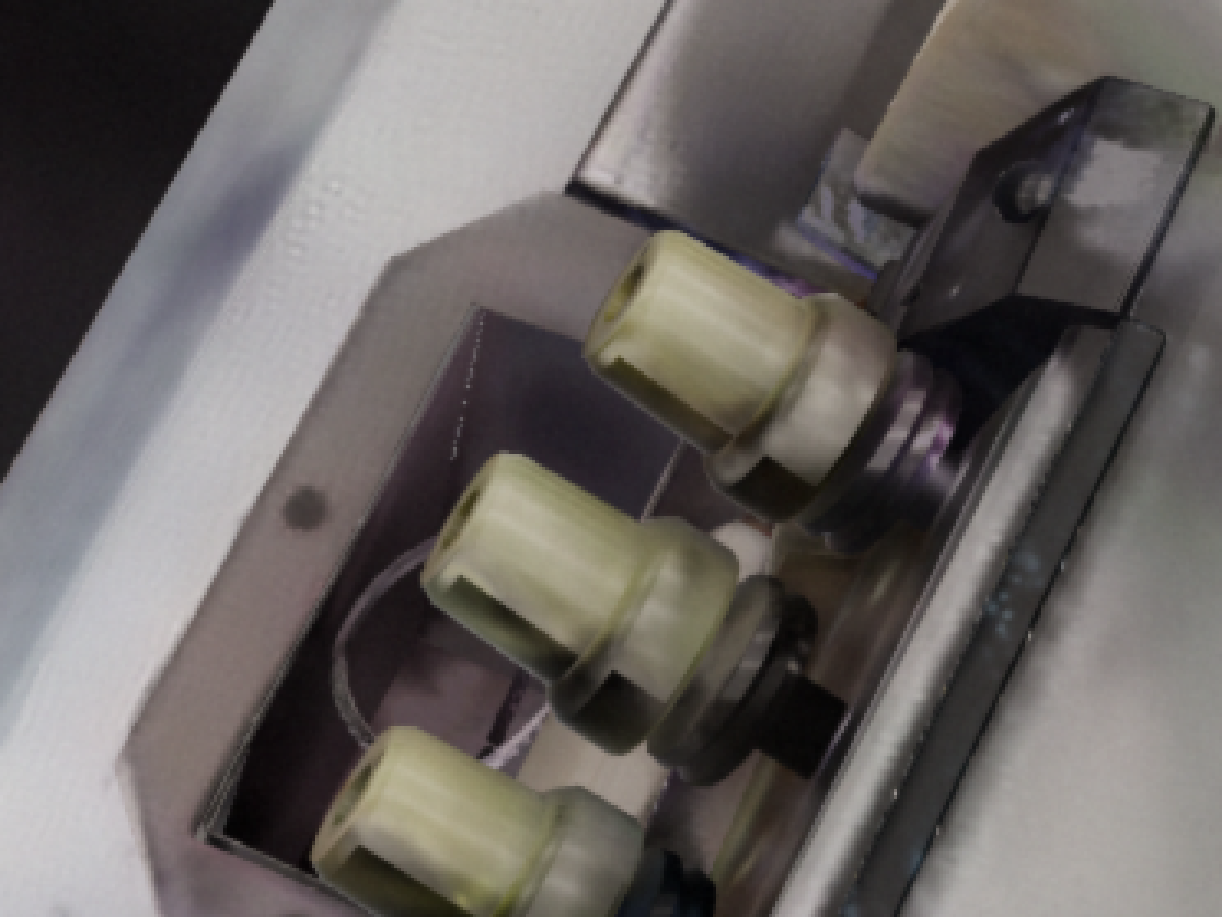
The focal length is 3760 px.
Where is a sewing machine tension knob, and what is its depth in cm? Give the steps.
Location: (648, 599)
Edge pixels: (446, 516), (696, 666)
Size in pixels = √((696 - 446)² + (666 - 516)²) = 292 px
True size ≈ 3.5 cm
Distance = focal length · true size / size in pixels = 3760 · 3.5 / 292 = 45.1 cm
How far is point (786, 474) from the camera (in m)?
0.43
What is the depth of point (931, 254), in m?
0.45
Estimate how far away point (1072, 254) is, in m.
0.42
